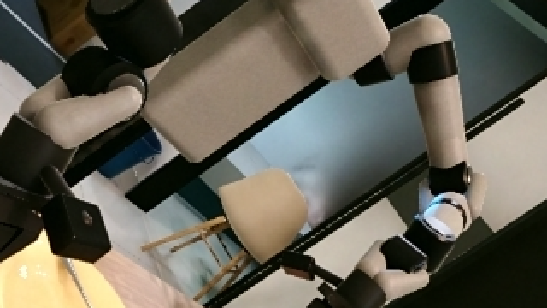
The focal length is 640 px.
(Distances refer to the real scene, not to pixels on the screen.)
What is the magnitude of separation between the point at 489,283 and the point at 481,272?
4.9cm

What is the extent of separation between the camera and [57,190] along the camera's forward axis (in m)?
0.469

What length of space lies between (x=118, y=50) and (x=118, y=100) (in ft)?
0.143

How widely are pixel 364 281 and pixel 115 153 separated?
597mm

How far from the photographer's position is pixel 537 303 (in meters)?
2.169

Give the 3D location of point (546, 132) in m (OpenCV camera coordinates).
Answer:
(1.022, -0.081, 2.433)

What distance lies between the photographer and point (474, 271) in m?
2.327

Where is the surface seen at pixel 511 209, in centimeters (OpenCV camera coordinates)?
(85.8, 20.0, 233.3)

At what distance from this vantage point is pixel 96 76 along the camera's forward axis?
0.497 meters

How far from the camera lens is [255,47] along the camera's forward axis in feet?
3.332

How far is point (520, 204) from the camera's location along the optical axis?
232.8 centimetres

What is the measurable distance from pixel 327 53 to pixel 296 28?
75 millimetres

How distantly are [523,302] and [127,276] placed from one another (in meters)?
1.742

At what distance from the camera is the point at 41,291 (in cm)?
62.7

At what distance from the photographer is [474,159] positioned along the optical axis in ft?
8.238

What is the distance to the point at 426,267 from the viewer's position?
0.846 meters

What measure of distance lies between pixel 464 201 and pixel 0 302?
755 millimetres

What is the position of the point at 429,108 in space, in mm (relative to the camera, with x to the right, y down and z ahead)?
(272, -79, 1124)
